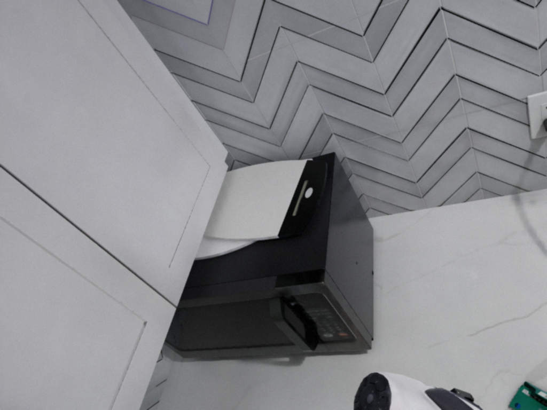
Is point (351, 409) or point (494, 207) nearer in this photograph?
point (351, 409)

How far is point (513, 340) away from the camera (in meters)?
0.863

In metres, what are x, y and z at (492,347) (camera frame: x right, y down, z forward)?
(0.460, 0.299, 0.872)

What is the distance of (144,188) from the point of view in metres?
0.832

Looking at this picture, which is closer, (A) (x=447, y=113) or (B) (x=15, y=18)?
(B) (x=15, y=18)

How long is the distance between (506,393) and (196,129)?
870mm

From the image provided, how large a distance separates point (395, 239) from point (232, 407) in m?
0.622

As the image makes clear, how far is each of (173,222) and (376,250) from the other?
0.587 m

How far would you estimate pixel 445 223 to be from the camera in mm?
1125

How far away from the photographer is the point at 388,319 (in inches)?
40.20

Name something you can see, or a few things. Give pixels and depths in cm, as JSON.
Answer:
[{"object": "white black slab", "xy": [237, 216], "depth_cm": 98.9}]

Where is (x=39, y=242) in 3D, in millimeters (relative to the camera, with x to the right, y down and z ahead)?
(-349, 56, 619)

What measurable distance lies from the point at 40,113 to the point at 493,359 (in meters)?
0.967

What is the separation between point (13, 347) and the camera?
22.46 inches

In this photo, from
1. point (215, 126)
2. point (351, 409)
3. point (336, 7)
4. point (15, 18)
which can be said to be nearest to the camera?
point (15, 18)

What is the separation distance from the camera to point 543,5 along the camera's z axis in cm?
74.2

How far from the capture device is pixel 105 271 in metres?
0.712

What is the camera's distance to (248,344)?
41.50 inches
